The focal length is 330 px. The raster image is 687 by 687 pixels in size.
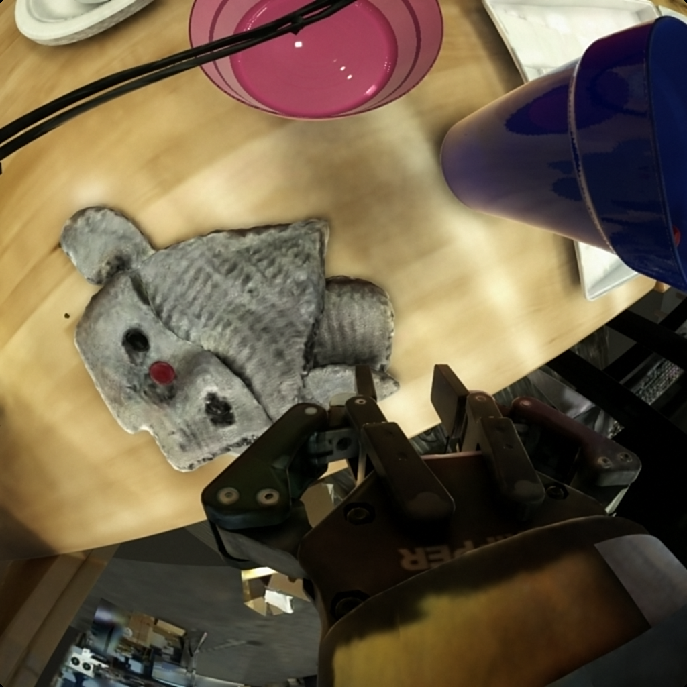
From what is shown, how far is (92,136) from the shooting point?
135mm

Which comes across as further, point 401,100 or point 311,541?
point 401,100

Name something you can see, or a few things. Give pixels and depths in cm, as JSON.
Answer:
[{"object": "grey knitted animal", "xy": [186, 335], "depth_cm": 18.9}]

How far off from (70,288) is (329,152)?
189 millimetres

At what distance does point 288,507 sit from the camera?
74 millimetres

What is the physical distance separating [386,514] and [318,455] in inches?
1.92

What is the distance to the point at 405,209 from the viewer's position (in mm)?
183

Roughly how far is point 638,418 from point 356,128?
0.736 meters

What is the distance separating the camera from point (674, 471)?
38.0cm

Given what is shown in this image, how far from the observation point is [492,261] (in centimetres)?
20.2

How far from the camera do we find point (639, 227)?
0.057m

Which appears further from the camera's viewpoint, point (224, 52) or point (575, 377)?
point (575, 377)

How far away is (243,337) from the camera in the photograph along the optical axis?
19.3 centimetres

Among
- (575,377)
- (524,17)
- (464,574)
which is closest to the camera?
(464,574)

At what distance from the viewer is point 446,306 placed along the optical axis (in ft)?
0.691

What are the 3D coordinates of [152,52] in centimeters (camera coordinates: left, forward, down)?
(11.4, 12.1, -17.4)

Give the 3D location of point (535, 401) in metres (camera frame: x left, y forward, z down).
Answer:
(-0.077, 0.118, 0.023)

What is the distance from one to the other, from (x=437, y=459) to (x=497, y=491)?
23 mm
